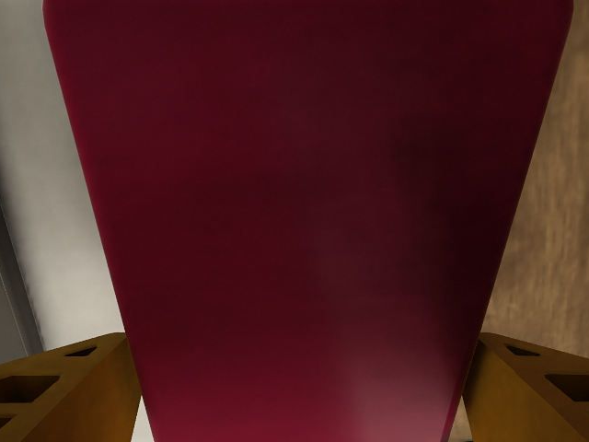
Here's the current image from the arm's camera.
[request] Compute the depth of the surface at (286, 252) in camera coordinates. (Unit: m) Answer in JSON.
[reply] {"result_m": 0.070}
[request] Estimate the true distance between the surface at (101, 422) and the surface at (286, 252). (Unit: m) Answer in JSON.
[reply] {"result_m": 0.046}
[request] For this image, is the surface at (326, 392) less than 0.052 meters away from the camera? Answer in JSON.
[reply] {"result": false}
[request] Please determine how far apart the surface at (326, 392) and the surface at (581, 364) are. (Unit: m) Answer in JSON.
[reply] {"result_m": 0.047}
[request] What depth would a depth sensor at the camera report for the surface at (23, 53)? (Unit: m) Answer in JSON.
[reply] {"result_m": 0.092}
[request] More than 0.04 meters between the camera and the surface at (134, 133)? Answer in JSON.
[reply] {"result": true}
[request] is the surface at (101, 422) behind the surface at (87, 327) depth-wise
Answer in JSON.
[reply] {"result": false}
